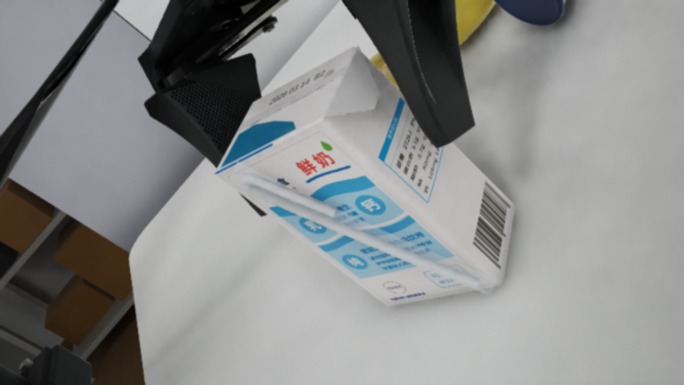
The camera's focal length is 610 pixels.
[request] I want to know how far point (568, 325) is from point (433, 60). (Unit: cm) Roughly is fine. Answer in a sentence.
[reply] The estimated distance from point (433, 60) to point (568, 325) is 10 cm.
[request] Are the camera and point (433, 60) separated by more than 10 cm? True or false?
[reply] True.
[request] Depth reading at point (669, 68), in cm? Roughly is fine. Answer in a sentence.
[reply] The depth of point (669, 68) is 25 cm.
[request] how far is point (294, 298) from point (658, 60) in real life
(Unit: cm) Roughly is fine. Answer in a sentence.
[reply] The real-world distance between point (658, 60) and point (294, 298) is approximately 22 cm.
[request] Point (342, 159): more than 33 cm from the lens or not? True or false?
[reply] False.
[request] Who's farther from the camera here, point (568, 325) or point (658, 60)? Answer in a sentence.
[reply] In terms of distance to the camera, between point (568, 325) and point (658, 60) the larger belongs to point (658, 60).
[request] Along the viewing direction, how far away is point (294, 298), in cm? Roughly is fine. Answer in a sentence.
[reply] The distance between the camera and point (294, 298) comes out to 35 cm.
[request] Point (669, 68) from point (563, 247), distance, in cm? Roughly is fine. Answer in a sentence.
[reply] The direct distance between point (669, 68) and point (563, 247) works out to 9 cm.
